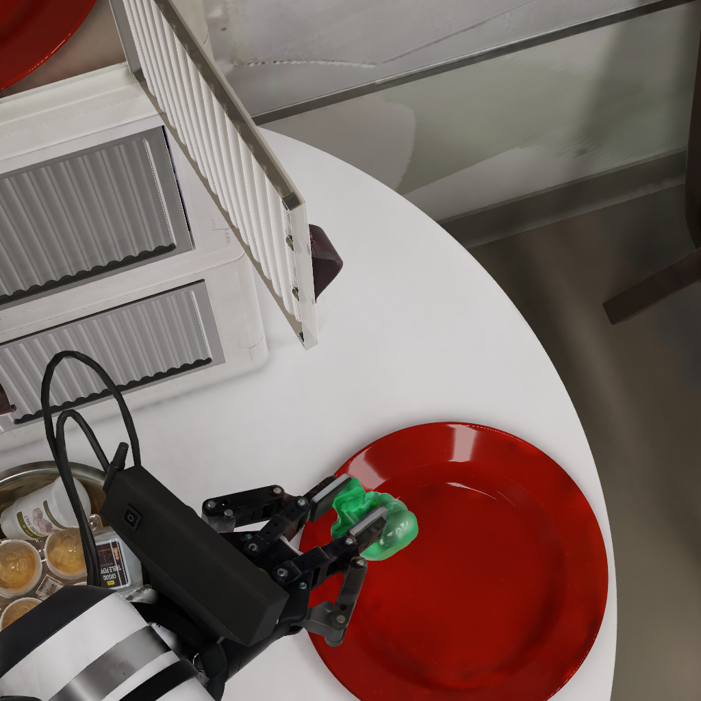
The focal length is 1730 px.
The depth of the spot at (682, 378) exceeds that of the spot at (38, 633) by four feet.
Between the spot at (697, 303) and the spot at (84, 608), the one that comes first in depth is the spot at (84, 608).
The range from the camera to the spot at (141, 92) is three feet.
